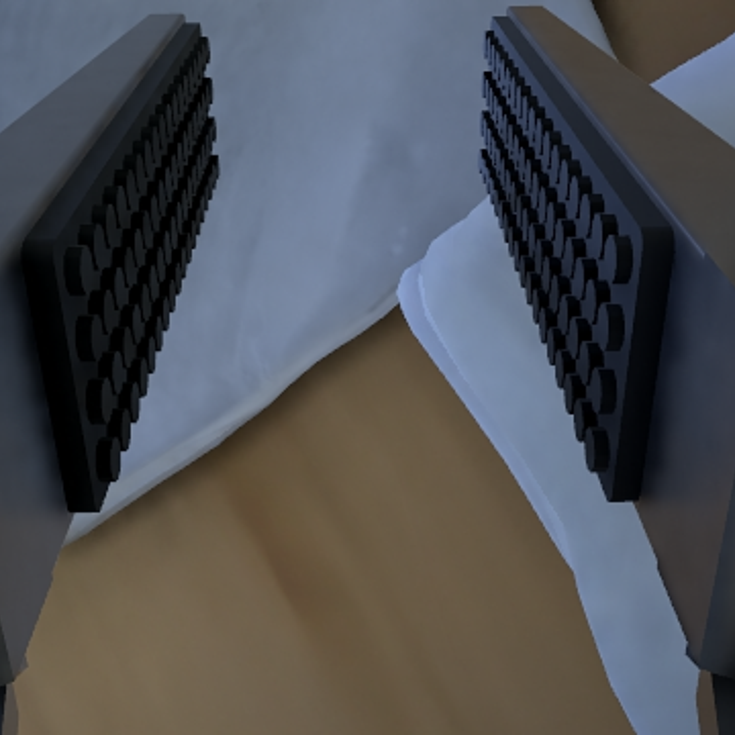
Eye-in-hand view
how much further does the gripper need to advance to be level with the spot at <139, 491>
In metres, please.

0.135

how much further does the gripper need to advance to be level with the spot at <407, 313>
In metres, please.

0.073

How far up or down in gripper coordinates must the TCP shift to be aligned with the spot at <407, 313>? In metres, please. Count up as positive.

-0.064

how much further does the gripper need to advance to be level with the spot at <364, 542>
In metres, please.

0.110

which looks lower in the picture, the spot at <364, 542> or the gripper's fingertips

the spot at <364, 542>

